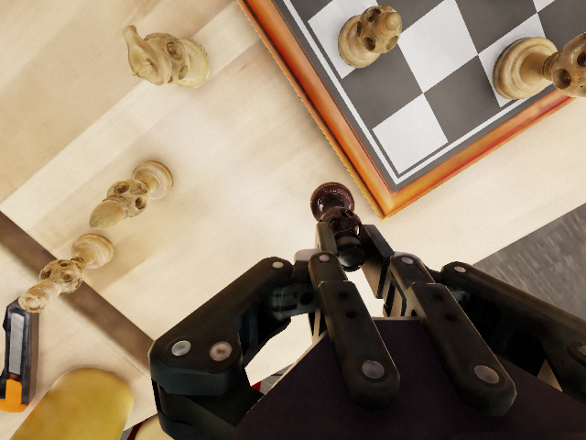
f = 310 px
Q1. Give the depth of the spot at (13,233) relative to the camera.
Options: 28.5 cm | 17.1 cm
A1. 28.5 cm

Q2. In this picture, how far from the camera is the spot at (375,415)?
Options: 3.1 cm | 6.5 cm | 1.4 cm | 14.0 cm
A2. 6.5 cm

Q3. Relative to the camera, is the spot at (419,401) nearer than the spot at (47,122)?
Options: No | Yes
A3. Yes

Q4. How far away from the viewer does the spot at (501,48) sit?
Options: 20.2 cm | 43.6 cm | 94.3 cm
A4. 20.2 cm

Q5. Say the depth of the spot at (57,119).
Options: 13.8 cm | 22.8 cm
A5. 22.8 cm

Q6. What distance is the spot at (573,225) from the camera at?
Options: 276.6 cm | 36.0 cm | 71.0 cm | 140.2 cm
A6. 140.2 cm

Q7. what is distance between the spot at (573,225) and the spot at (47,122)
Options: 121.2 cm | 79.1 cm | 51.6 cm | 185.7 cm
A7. 185.7 cm

